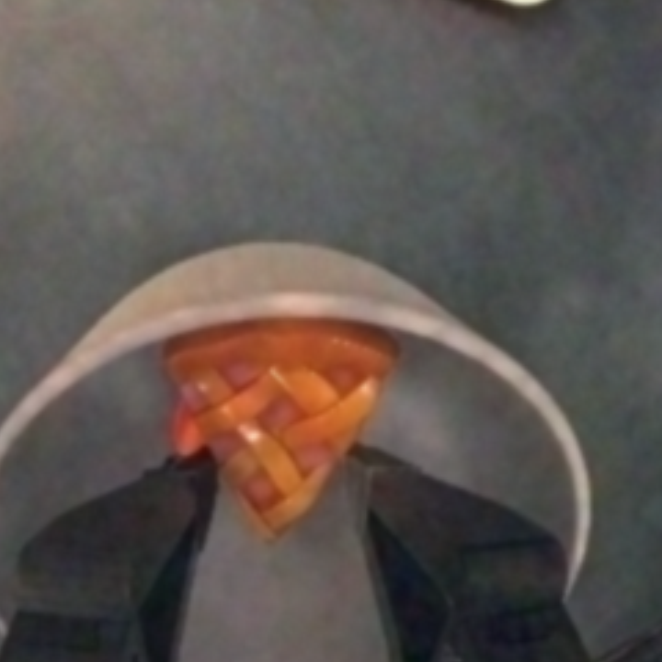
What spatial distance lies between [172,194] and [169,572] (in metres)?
0.115

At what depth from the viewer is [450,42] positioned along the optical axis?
0.160m

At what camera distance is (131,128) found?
0.155 meters

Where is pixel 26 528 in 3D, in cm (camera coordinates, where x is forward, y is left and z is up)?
(9.8, 6.7, -4.2)

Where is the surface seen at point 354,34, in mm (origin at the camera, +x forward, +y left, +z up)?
(155, -11, 95)

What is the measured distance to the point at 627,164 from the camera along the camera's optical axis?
0.598 ft

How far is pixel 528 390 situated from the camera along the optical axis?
7.9 cm

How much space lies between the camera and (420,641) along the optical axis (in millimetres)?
100

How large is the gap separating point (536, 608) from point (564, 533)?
0.029 m

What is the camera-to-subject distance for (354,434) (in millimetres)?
135

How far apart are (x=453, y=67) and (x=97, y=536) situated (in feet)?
0.554

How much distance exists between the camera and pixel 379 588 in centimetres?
11.5

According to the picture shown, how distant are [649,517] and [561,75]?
0.230m

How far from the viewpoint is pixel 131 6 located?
0.141 meters

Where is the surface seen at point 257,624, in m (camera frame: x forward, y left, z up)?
(0.148, 0.021, -0.091)

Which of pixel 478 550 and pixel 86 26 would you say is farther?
pixel 86 26

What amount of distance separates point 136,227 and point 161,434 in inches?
2.86

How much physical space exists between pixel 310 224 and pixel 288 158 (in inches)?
0.91

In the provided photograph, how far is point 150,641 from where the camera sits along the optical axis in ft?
0.308
